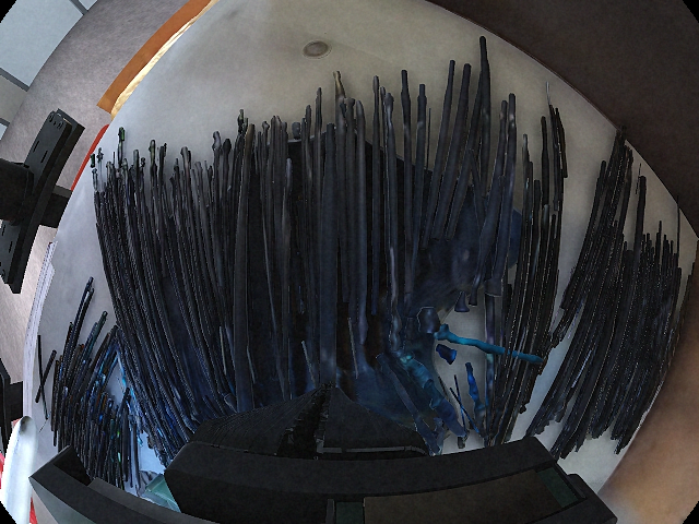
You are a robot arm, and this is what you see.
[request] Pick the nearer of the white paper strip at <33, 318> and the long thin rod at <333, 224>. Tell me briefly.
[reply] Closer: the long thin rod
[request] checking depth order, point <569, 288> or point <196, 521> nearer the camera? Tell me briefly.
[reply] Point <196, 521> is the nearer one.
[request] the depth at point <357, 319>? No need to be exact. Tell me briefly.
[reply] 15 centimetres, roughly.
[request] In this picture, how far from the camera is point <22, 261>? No need to be exact. Tell me briefly.
[reply] Roughly 18 centimetres.
[request] Is point <438, 478> nearer the camera than point <285, 295>, or is it the reverse? Tell me briefly.
[reply] It looks like point <438, 478> is nearer.
[request] Between the long thin rod at <333, 224> and point <569, 288>, what's the distance? No need to be exact. Tell me briefly.
[reply] Best guess: 17 centimetres.
[request] Compute the depth of point <267, 158> in camera coordinates. No need to be exact. Tell me briefly.
[reply] 17 centimetres or so.
